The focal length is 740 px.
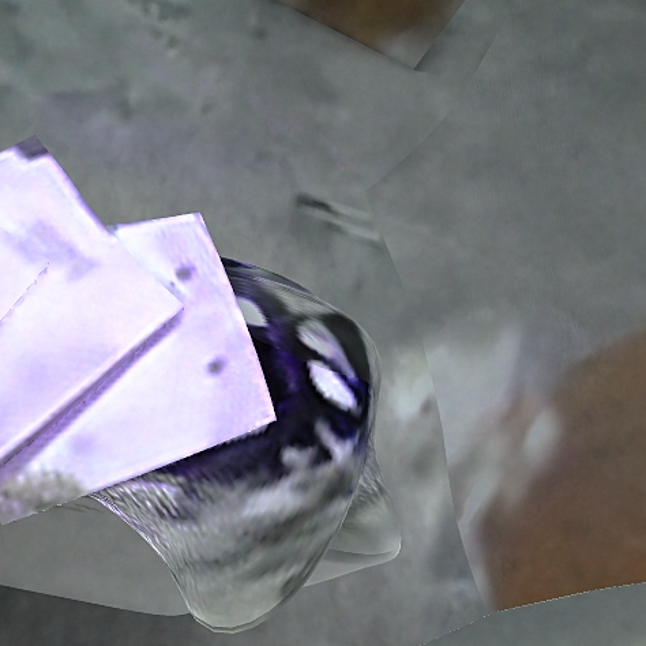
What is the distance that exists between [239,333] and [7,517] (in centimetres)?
13.8

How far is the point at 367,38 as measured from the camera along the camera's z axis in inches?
53.53

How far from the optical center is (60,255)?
35.5 cm

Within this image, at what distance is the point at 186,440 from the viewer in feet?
1.13

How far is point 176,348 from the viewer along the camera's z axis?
0.36m

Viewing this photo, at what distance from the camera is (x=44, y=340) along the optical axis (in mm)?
335

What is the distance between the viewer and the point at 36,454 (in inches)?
12.43

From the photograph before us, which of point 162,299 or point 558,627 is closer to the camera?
point 558,627

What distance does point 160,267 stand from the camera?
0.38m

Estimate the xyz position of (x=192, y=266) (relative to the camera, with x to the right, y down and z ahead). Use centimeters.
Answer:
(-6.8, -3.0, 38.3)

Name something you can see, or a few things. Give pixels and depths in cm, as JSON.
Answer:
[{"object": "pale lavender paper slip", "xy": [154, 419], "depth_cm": 34.3}]

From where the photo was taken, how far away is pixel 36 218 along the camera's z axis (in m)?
0.36

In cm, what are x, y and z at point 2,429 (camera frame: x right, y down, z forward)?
(-13.8, 4.6, 31.3)

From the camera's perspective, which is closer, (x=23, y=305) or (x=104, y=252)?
(x=23, y=305)

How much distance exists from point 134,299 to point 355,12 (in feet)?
3.65

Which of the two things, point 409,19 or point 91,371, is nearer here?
point 91,371

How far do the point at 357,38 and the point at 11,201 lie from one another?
113.0 cm

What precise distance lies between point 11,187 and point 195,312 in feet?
0.36
